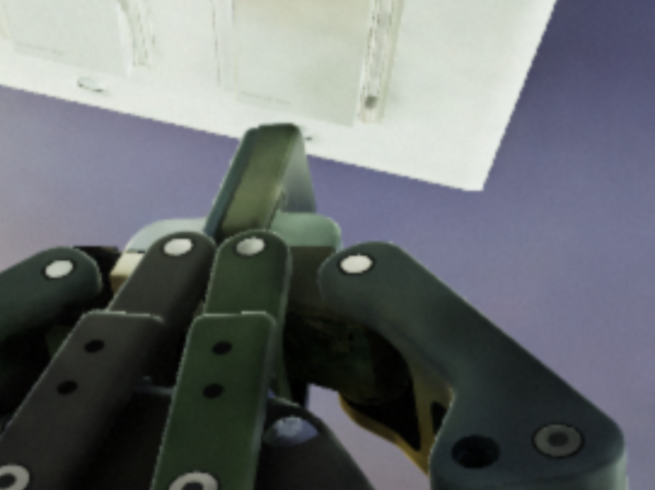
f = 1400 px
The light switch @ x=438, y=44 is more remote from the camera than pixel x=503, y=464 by 2.8 inches.
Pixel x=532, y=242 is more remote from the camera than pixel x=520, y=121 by 2.4 inches.
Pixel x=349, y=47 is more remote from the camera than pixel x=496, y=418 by 2.7 inches.
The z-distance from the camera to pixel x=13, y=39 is 10.7 inches.
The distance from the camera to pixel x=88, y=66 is 10.9 inches.
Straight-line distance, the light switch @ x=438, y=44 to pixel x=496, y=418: 3.3 inches.
